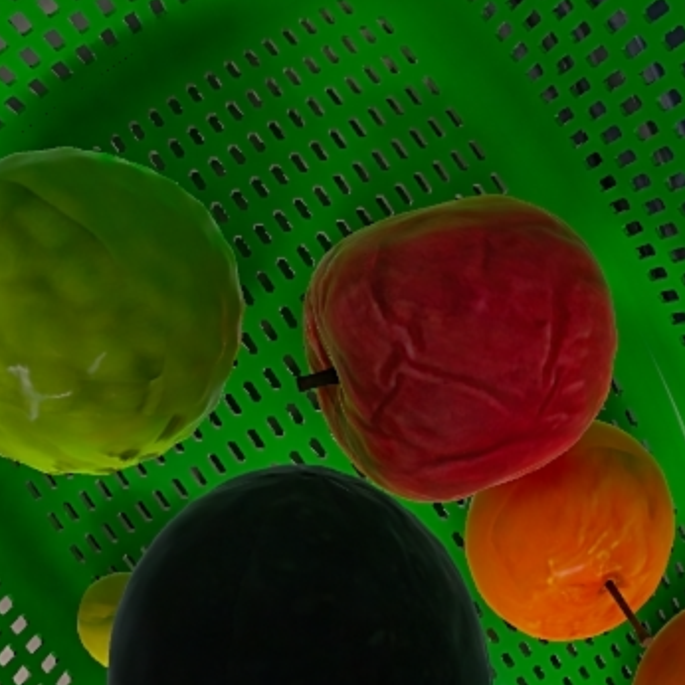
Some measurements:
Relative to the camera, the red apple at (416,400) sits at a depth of 11.6 centimetres.
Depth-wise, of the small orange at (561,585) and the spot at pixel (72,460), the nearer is the spot at pixel (72,460).
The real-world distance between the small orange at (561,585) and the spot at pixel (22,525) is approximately 15.4 centimetres.
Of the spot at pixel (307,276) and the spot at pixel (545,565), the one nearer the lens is the spot at pixel (545,565).
